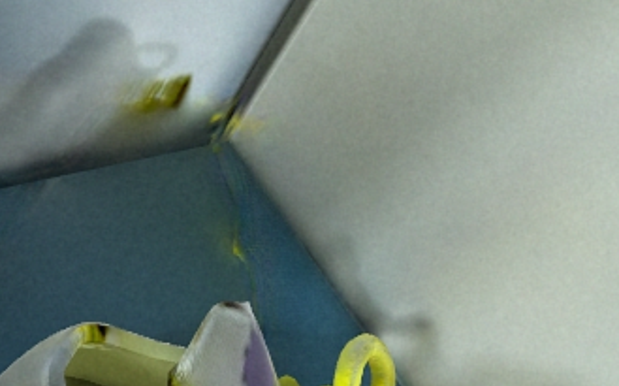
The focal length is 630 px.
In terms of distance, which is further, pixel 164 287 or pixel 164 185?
pixel 164 185

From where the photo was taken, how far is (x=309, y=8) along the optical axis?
1.107 ft

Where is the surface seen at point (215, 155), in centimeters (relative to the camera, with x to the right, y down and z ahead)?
(-5.8, -2.3, 38.6)

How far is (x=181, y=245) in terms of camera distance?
0.33m

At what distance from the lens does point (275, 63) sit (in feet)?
1.19

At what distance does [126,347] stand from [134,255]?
12.2 centimetres

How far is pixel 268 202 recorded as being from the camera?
1.262 feet

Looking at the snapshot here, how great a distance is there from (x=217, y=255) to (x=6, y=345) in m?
0.12

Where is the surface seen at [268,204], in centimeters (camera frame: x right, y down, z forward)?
(-2.6, 0.7, 38.4)

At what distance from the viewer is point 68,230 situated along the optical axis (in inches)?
11.71

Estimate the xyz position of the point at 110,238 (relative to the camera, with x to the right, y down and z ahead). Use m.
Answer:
(-0.100, 0.023, 0.307)

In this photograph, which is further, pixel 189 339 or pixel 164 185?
pixel 164 185

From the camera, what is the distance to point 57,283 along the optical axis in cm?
27.7

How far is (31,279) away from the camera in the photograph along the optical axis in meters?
0.27

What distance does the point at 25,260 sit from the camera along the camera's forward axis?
0.28 metres

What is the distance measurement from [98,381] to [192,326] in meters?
0.08

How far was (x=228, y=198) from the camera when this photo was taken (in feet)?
1.21

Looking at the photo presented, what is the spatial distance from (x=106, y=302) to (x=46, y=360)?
12.0cm

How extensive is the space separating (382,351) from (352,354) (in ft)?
0.04

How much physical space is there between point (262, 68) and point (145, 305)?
15.6cm
